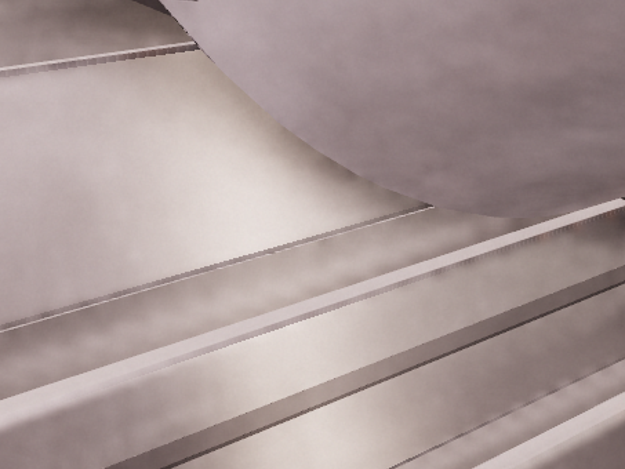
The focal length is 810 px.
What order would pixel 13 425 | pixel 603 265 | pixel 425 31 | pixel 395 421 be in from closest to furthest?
1. pixel 425 31
2. pixel 13 425
3. pixel 395 421
4. pixel 603 265

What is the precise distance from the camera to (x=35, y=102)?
0.10 metres

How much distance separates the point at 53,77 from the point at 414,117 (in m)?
0.04

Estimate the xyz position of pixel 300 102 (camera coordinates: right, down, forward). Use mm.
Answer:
(-1, -14, 88)

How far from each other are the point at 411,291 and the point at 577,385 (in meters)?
0.05

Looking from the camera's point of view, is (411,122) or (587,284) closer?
(411,122)

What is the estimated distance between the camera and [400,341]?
12.7 cm

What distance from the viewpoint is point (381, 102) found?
83mm

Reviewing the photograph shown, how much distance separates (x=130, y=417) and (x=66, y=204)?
0.095ft

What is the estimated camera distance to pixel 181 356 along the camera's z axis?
110mm

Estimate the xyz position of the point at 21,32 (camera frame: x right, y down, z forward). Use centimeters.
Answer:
(-3.7, -2.5, 10.3)

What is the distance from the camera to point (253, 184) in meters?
0.11

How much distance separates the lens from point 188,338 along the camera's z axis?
11.8 centimetres

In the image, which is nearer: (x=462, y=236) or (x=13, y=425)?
(x=13, y=425)

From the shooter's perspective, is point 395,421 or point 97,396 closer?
point 97,396

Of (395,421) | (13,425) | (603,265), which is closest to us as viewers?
(13,425)

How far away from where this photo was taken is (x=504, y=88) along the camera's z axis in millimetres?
74

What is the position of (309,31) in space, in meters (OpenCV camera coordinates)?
(0.000, -0.020, 0.078)

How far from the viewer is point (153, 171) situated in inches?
4.14

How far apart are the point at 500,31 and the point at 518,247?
3.01 inches

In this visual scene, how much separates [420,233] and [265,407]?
41 millimetres

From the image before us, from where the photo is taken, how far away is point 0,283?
3.83 inches

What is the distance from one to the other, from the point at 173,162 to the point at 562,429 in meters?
0.09
